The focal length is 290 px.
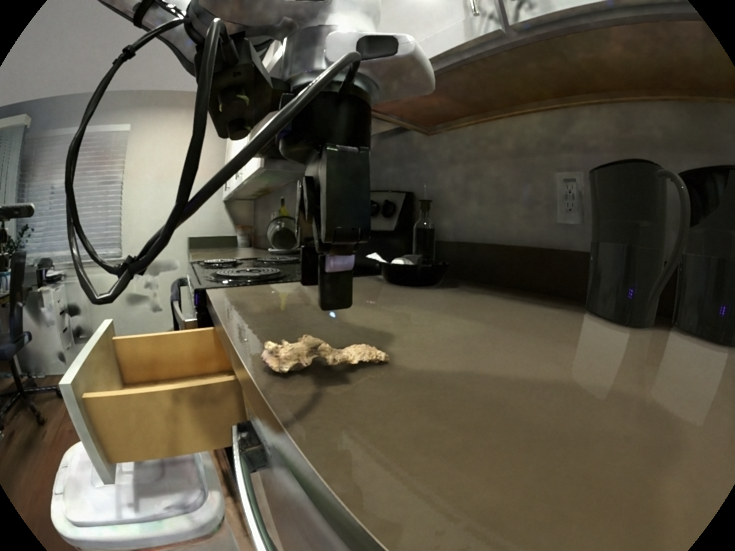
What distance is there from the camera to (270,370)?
0.229 metres

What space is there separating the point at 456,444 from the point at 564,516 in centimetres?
7.6

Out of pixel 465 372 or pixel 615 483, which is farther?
pixel 465 372

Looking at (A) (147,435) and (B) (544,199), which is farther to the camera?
(B) (544,199)

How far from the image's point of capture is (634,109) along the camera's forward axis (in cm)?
35.1

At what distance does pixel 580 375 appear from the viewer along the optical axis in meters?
0.203

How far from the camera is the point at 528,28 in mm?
284

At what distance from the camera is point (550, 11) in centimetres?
22.7

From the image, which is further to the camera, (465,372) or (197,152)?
(465,372)

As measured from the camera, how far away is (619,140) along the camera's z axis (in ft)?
1.311

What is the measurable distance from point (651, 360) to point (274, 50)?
6.082ft

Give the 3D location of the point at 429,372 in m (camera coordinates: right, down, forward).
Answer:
(0.053, 0.083, 0.236)

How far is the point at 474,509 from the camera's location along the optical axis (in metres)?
0.092

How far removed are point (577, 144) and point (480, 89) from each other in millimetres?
252

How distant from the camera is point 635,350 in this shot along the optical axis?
233mm

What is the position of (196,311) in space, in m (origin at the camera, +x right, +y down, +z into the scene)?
(-0.378, 0.079, 0.563)

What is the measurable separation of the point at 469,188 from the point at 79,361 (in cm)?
90.9
